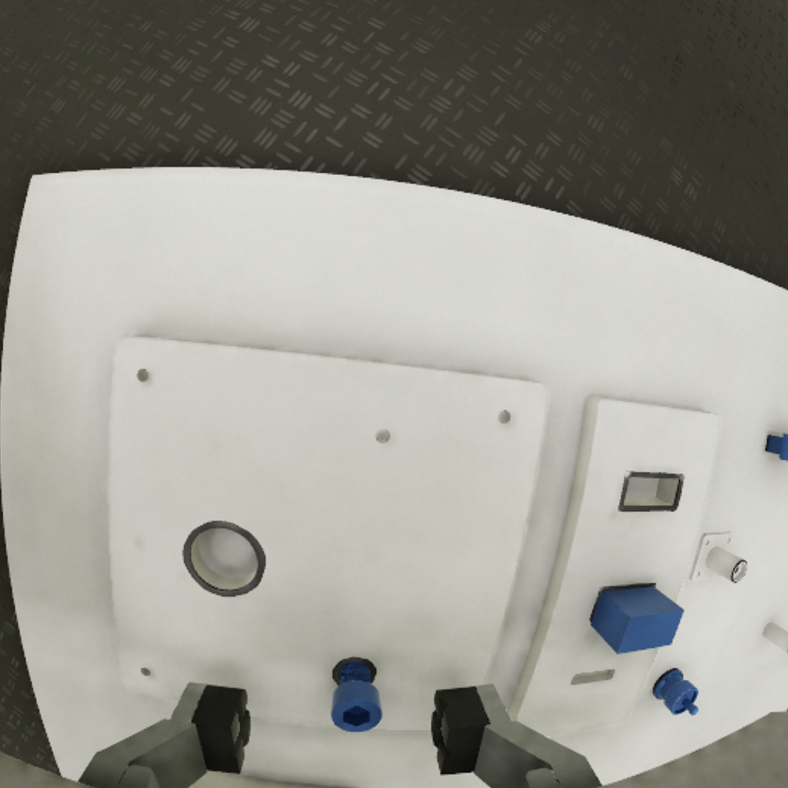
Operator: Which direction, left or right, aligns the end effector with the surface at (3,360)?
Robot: left
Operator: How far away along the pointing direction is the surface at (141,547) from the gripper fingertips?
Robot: around 13 mm
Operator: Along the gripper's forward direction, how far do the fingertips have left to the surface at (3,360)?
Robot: around 22 mm
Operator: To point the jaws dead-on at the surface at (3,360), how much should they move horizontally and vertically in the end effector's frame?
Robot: left 105 mm / up 89 mm
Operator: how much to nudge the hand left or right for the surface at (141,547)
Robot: left 53 mm
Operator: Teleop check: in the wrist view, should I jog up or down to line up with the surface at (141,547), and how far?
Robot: up 39 mm
